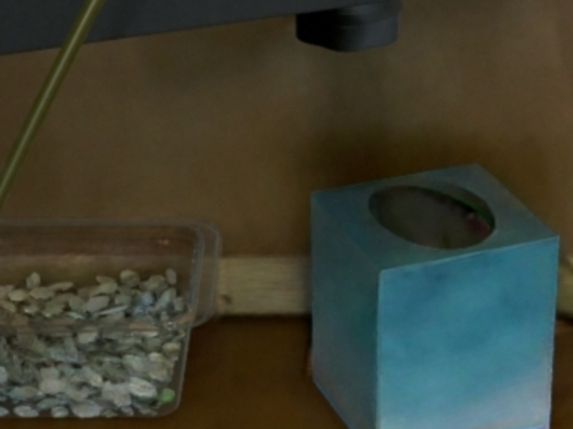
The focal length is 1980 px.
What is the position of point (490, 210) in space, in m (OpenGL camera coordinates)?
(0.119, 0.002, -1.151)

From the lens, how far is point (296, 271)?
1.286 m

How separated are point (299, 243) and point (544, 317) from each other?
199mm

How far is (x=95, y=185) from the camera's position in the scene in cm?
126.3

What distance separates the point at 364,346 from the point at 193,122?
0.203 metres

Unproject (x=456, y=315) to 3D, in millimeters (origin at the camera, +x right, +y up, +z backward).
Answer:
(96, -57, -1117)

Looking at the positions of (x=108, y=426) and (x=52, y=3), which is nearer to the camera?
(x=52, y=3)

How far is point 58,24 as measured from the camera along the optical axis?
0.583 metres

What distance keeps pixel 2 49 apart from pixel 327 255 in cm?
60.0

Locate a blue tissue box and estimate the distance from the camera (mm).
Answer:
(449,296), 1110 mm

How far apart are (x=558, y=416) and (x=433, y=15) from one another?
25.6 centimetres

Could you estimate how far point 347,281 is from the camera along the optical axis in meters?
1.142

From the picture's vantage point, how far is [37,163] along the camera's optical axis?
49.54 inches

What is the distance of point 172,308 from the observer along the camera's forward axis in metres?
1.240

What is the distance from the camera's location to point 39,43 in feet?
1.913

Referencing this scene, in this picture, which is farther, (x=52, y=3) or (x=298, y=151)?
(x=298, y=151)

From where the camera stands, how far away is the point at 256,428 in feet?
3.885
